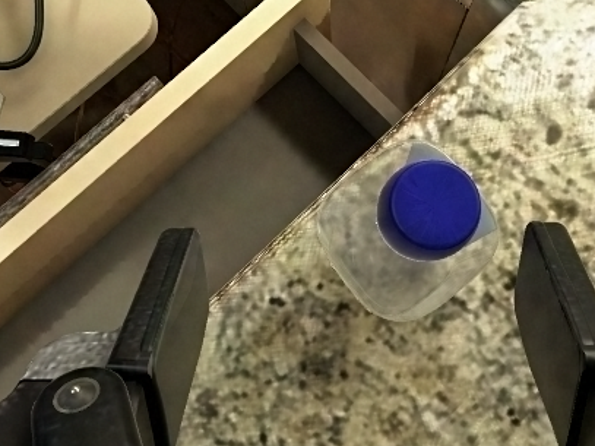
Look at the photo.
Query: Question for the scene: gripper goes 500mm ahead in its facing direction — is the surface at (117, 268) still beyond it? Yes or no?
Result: no
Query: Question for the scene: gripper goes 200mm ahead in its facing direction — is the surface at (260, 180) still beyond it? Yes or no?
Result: yes
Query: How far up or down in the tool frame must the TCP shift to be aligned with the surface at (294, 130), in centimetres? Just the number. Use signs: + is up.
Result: -13.9
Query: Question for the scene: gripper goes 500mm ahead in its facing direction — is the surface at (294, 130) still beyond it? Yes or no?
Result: no
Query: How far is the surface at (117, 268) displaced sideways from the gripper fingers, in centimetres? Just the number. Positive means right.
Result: -18.5
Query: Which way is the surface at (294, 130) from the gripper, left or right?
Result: left
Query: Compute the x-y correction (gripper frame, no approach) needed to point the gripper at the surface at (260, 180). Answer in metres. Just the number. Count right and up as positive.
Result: -0.074, -0.170
